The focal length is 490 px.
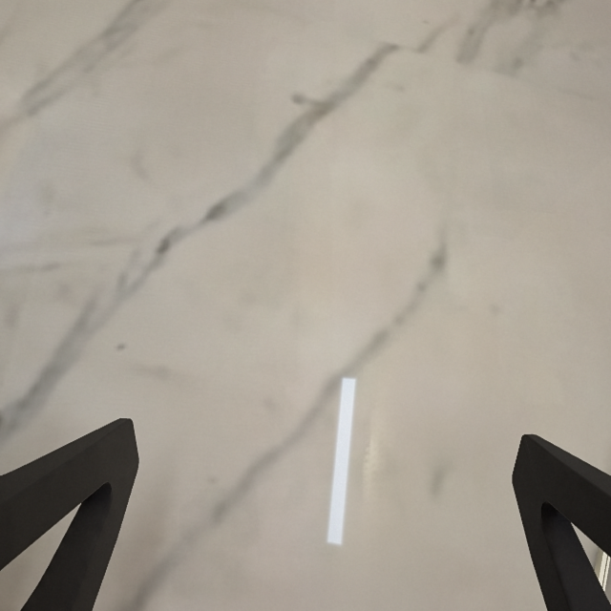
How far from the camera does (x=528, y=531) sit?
10.5 cm

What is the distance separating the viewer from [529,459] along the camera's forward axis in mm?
106

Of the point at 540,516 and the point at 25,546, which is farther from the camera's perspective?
the point at 540,516

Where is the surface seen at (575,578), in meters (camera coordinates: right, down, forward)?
(0.051, 0.051, 0.092)

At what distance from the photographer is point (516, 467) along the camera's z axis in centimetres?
11.3

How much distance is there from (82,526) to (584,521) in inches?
3.74

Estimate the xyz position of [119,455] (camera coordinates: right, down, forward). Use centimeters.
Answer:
(-4.1, 3.3, 10.7)

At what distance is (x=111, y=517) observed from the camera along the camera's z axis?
10.3 centimetres

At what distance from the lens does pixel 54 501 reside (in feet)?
0.27

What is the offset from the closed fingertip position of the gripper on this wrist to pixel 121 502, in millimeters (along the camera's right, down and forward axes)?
(-45, 10, -6)

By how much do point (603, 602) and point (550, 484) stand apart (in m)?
0.02

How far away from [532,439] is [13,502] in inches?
3.84

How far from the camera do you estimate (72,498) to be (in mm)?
87

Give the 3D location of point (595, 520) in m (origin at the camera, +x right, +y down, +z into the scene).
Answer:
(0.048, 0.036, 0.081)

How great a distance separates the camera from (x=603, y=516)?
79mm

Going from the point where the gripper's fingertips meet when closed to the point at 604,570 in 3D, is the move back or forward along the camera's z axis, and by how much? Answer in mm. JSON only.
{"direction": "forward", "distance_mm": 376}

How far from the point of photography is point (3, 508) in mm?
70

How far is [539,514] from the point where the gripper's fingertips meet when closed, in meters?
0.05

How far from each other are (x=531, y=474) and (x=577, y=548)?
1.5 centimetres

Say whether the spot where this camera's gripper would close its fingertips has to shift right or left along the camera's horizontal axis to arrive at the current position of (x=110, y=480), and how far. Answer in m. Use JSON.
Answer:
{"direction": "left", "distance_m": 0.045}

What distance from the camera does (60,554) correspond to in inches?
3.75

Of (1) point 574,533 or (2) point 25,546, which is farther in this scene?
(1) point 574,533

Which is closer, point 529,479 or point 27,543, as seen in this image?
point 27,543

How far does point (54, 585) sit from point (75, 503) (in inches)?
0.69
